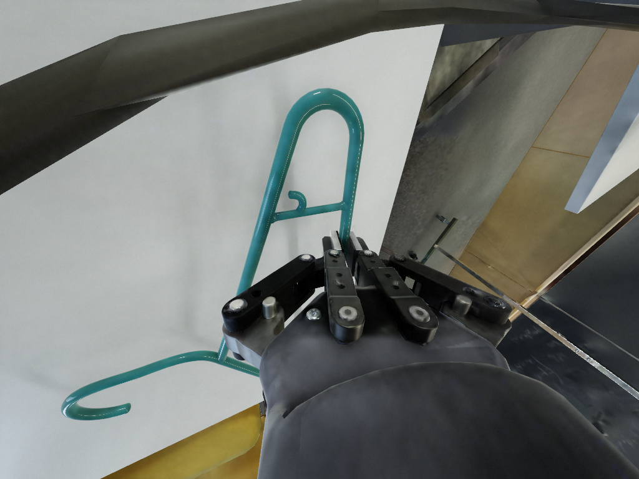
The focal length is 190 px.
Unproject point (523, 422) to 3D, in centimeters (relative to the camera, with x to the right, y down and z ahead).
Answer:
(2.9, 2.6, 2.8)

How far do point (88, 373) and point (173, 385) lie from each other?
3.54 inches

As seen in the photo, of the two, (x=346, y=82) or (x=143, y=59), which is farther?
(x=346, y=82)

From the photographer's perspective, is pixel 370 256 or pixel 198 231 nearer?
pixel 370 256

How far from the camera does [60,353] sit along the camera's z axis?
155 mm

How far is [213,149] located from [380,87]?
120 mm

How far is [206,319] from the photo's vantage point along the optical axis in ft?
0.65

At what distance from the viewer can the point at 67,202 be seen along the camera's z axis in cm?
10.6

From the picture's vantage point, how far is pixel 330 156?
15.1 cm

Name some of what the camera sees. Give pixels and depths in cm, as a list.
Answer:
- metal clothing rack [628,389]: 80.9 cm
- green clothing hanger [278,166]: 9.8 cm

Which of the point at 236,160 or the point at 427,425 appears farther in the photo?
the point at 236,160

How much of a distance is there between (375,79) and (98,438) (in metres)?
0.48

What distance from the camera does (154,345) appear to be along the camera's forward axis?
0.19m

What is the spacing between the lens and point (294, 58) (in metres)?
0.11

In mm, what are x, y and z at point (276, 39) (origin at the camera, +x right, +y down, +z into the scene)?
(-5, -22, 22)

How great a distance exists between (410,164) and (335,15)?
4.299 feet

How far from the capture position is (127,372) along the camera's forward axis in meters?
0.15

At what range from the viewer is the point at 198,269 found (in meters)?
0.16
